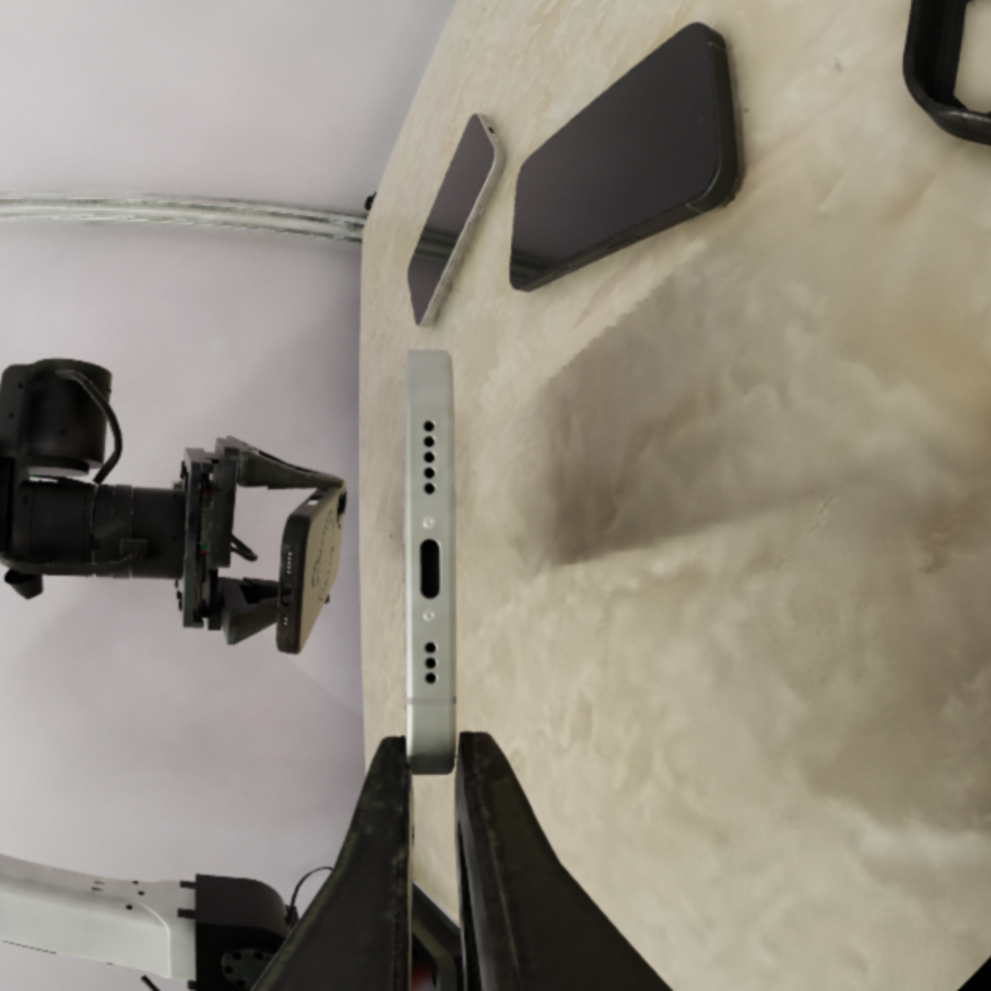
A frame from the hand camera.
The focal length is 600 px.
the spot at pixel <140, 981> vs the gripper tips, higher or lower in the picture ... lower
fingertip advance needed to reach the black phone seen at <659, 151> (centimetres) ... 13.1
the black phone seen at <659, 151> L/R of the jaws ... right
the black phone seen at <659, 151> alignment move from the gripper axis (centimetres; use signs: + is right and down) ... [7.8, -10.6]
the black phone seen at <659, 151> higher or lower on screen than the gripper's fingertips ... higher
